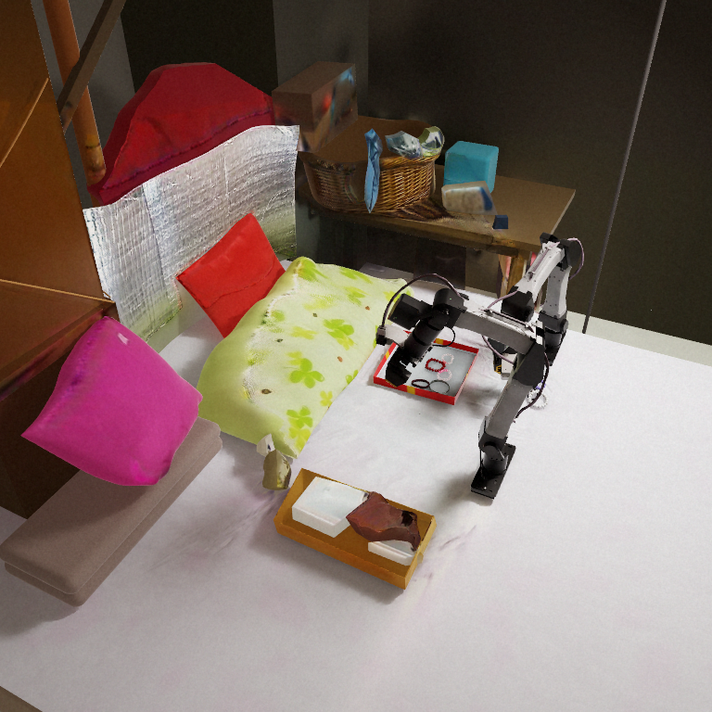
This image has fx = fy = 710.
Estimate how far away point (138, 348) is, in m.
1.787
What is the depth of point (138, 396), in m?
1.709
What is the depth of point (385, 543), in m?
1.703
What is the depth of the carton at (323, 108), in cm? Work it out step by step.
Real size: about 25.8 cm
Edges: (300, 72), (340, 133)
Apparent size = sqrt((340 - 300)^2 + (133 - 72)^2) = 73 px
Distance = focal length * real size / apparent size = 710 * 25.8 / 73 = 250.9 cm
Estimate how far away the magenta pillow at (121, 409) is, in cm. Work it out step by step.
Real size: about 34.5 cm
Edges: (59, 372), (180, 445)
Apparent size = sqrt((180 - 59)^2 + (445 - 372)^2) = 141 px
Distance = focal length * real size / apparent size = 710 * 34.5 / 141 = 173.7 cm
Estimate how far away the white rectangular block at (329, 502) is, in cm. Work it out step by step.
Real size: about 13.4 cm
Edges: (317, 530), (338, 483)
Apparent size = sqrt((338 - 317)^2 + (530 - 483)^2) = 51 px
Distance = focal length * real size / apparent size = 710 * 13.4 / 51 = 186.5 cm
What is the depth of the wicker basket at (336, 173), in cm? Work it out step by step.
Real size: about 50.1 cm
Edges: (301, 159), (434, 171)
Apparent size = sqrt((434 - 301)^2 + (171 - 159)^2) = 134 px
Distance = focal length * real size / apparent size = 710 * 50.1 / 134 = 265.5 cm
